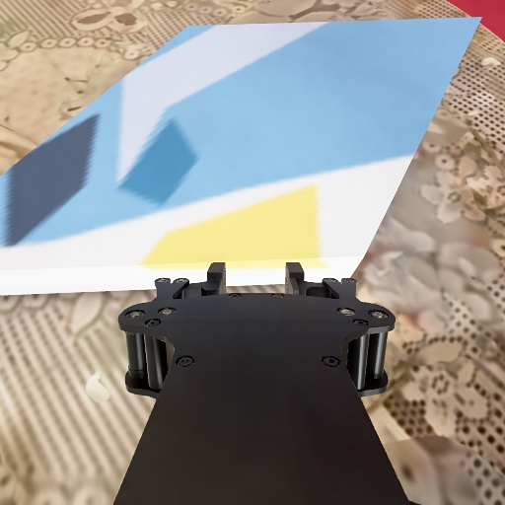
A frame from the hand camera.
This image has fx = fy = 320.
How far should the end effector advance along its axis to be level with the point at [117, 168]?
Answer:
Approximately 4.0 inches.
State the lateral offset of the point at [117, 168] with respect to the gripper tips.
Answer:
From here, 4.3 inches left.
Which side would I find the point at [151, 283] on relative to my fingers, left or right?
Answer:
Left.
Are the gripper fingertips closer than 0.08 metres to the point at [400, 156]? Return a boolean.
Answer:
False
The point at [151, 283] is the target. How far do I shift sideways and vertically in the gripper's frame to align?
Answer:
It's 3.1 inches left and 1.1 inches down.
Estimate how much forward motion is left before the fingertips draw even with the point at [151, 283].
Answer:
Around 2.7 inches forward.
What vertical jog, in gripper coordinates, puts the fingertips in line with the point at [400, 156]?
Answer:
It's 2.7 inches up.
